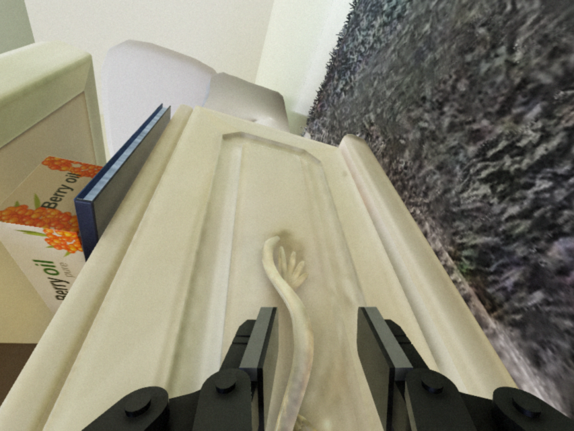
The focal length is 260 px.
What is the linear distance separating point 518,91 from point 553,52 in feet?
0.102

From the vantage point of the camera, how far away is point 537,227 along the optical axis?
18.1 cm

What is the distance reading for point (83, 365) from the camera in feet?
0.368

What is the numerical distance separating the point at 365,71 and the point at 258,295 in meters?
0.496

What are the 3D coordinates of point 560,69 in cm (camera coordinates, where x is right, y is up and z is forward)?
(21.2, 11.2, 18.6)

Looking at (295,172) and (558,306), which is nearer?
(558,306)

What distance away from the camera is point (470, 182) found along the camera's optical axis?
23.9 centimetres

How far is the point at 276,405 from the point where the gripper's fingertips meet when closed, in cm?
4.8

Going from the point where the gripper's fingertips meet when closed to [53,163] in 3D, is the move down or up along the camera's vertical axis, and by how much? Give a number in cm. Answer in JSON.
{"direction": "up", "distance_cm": 8.3}

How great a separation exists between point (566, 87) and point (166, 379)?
318 millimetres

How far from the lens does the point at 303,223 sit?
0.222m

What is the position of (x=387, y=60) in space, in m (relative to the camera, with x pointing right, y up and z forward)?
(0.170, 0.259, 0.422)

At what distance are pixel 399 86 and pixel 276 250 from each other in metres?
0.338

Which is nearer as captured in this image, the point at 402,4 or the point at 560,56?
the point at 560,56

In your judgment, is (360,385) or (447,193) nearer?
(360,385)

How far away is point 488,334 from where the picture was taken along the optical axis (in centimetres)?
20.0

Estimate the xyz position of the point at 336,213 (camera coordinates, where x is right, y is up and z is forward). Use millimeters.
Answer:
(50, 2, 251)

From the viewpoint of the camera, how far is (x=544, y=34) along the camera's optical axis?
200 mm

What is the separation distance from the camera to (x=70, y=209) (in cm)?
16.7

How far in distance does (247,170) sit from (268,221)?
0.070m

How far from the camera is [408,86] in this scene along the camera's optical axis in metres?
0.357

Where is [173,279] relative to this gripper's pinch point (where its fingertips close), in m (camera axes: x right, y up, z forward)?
(-0.077, 0.012, 0.048)

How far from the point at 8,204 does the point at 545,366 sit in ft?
1.145

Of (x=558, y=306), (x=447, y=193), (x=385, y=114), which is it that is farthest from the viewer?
(x=385, y=114)

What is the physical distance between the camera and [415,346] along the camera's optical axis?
16.7 cm

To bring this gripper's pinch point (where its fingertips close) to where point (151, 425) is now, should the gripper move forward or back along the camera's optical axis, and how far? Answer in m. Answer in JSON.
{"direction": "back", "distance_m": 0.047}

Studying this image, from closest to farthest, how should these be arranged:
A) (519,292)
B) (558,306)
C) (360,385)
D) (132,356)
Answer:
(132,356) → (360,385) → (558,306) → (519,292)
